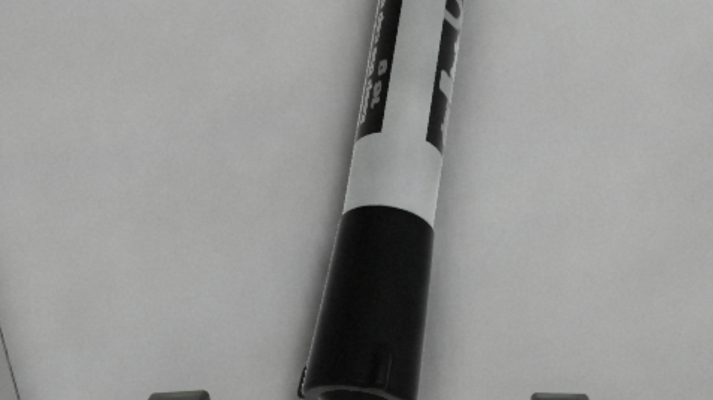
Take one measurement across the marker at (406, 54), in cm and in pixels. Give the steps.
Actual size ≈ 1.5 cm
Edges: (370, 49), (455, 62)
Size in the image = √((455 − 370)² + (62 − 49)²) = 86 px
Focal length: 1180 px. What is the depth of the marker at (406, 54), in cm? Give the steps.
Distance from the camera = focal length × actual size ÷ size in the image = 1180 × 1.5 ÷ 86 = 20.6 cm
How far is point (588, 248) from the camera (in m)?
0.211
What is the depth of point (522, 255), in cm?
21.0
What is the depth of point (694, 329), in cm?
20.5
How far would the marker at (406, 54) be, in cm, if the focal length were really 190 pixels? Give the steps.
Distance from the camera = focal length × actual size ÷ size in the image = 190 × 1.5 ÷ 86 = 3.3 cm
